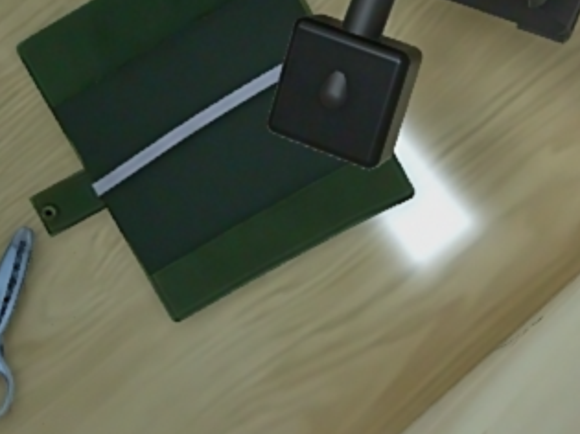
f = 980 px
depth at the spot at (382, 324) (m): 0.671
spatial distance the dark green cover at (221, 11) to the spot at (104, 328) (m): 0.235
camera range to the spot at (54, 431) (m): 0.714
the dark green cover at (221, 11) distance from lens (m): 0.677
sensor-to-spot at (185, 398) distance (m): 0.697
